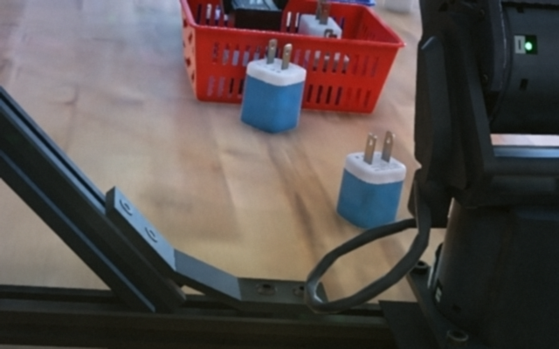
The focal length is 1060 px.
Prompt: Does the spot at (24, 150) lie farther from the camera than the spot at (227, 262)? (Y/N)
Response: N

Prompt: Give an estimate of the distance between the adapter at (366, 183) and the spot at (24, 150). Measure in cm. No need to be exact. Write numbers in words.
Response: twenty-two centimetres

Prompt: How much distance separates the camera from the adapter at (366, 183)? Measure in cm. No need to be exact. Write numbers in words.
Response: fifty-seven centimetres

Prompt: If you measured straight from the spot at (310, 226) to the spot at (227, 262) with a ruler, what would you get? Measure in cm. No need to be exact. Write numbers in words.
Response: seven centimetres

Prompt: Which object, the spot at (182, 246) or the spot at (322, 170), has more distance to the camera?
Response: the spot at (322, 170)

